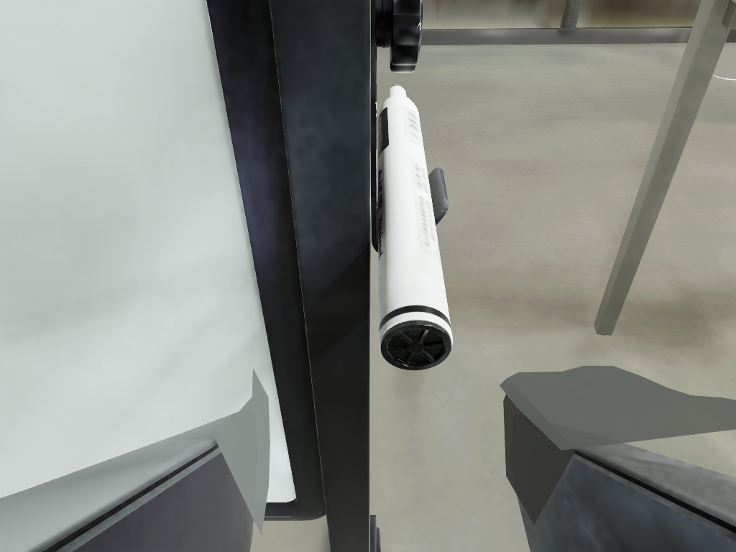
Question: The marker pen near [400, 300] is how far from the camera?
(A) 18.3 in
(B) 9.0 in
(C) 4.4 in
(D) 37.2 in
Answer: (C) 4.4 in

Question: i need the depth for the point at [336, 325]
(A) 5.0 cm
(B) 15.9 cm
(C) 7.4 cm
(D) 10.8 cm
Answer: (B) 15.9 cm

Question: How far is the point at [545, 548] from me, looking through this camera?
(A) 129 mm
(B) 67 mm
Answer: (B) 67 mm

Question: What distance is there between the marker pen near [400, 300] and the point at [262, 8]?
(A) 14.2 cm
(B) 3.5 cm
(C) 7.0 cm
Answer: (C) 7.0 cm

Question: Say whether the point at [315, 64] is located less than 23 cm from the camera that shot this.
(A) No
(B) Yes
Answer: (B) Yes

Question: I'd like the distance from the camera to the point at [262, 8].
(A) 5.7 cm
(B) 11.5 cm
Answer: (B) 11.5 cm

